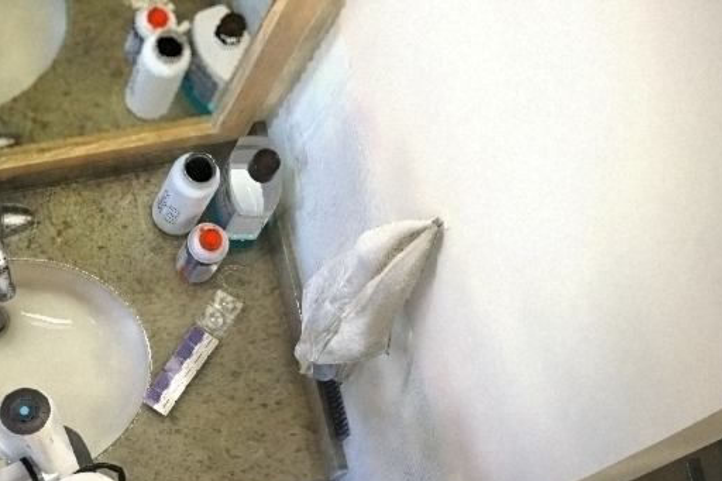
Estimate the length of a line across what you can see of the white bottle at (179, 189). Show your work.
Physical span: about 7.1 cm
Edges: (165, 182), (207, 204)
Span in pixels = sqrt((207 - 165)^2 + (204 - 182)^2) = 47 px
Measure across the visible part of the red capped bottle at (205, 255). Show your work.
Physical span: about 6.5 cm
Edges: (184, 241), (219, 264)
Span in pixels = sqrt((219 - 184)^2 + (264 - 241)^2) = 42 px
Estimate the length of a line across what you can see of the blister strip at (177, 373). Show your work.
Physical span: about 14.5 cm
Edges: (153, 407), (206, 333)
Span in pixels = sqrt((206 - 153)^2 + (407 - 333)^2) = 91 px
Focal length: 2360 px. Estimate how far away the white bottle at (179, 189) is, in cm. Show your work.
Depth = focal length * physical span / span in pixels = 2360 * 7.1 / 47 = 356.5 cm
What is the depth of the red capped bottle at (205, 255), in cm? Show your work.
Depth = focal length * physical span / span in pixels = 2360 * 6.5 / 42 = 365.2 cm
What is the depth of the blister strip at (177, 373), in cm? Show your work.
Depth = focal length * physical span / span in pixels = 2360 * 14.5 / 91 = 376.0 cm
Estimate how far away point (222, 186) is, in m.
3.624
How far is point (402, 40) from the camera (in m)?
2.988
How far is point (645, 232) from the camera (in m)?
2.363
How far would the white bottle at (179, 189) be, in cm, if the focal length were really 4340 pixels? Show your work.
Depth = focal length * physical span / span in pixels = 4340 * 7.1 / 47 = 655.6 cm
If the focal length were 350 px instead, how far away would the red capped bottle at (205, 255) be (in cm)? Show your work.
Depth = focal length * physical span / span in pixels = 350 * 6.5 / 42 = 54.2 cm
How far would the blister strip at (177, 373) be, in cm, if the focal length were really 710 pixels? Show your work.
Depth = focal length * physical span / span in pixels = 710 * 14.5 / 91 = 113.1 cm
